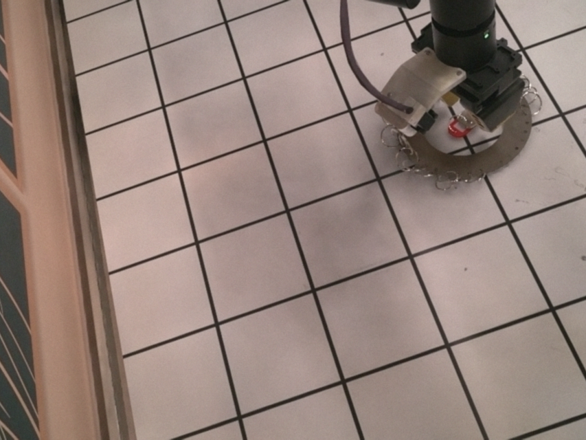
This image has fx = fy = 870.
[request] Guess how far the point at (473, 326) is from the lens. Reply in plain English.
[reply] It's roughly 79.2 cm from the lens.
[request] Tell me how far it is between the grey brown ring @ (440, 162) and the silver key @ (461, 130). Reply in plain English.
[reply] The distance is about 4.6 cm.
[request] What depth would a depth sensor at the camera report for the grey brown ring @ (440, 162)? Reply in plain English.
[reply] Approximately 89.0 cm.
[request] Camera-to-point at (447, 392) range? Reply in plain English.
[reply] Approximately 76.4 cm.
